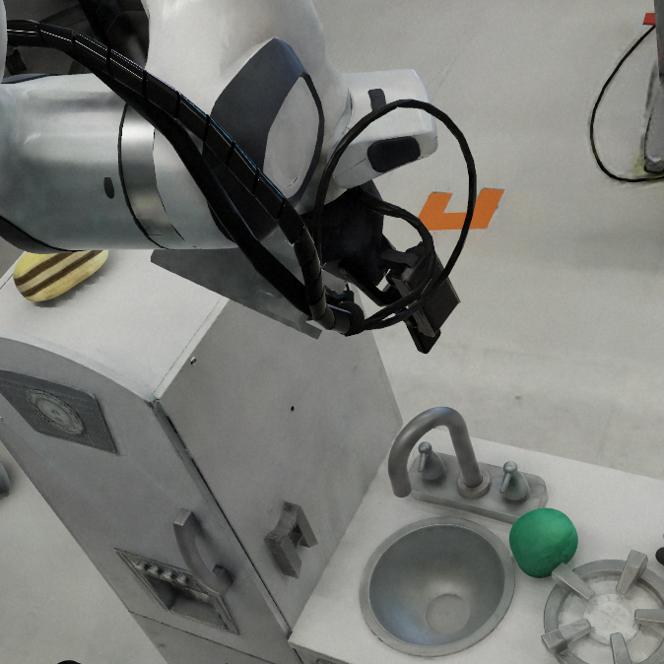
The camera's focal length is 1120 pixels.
Is it the surface at x=63, y=283 or the tap handle seen at x=521, y=492 that's closer to the camera? the surface at x=63, y=283
Determine whether the surface at x=275, y=298 or the toy sink bowl seen at x=427, y=609 is closer to the camera. the surface at x=275, y=298
Depth reading at the green ball seen at x=529, y=541? 111.2 cm
Is the surface at x=227, y=265 further away from the camera than the surface at x=298, y=345? no
Compare the depth of the grey tap seen at x=431, y=420 and the surface at x=161, y=422. Which is farther? the grey tap seen at x=431, y=420
Where along the depth axis is the surface at x=214, y=287, counting from the camera? 67.8 cm
